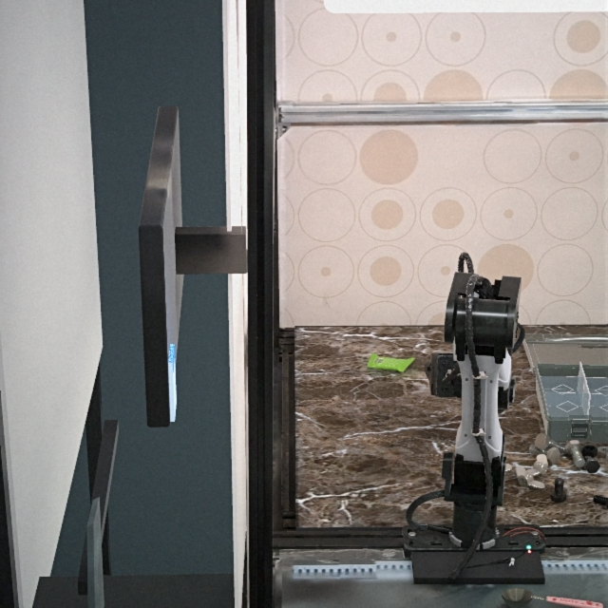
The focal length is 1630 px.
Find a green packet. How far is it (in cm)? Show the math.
Pixel: (383, 365)
Opposite edges: (369, 360), (408, 365)
Span in pixels = sqrt((408 - 369)**2 + (365 - 360)**2) = 39 px
Actual span ~ 7.0 cm
Distance = focal length * actual span / span in pixels = 1630 * 7.0 / 39 = 292.6 cm
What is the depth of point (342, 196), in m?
2.981
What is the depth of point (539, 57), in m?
2.879
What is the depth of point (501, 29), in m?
2.858
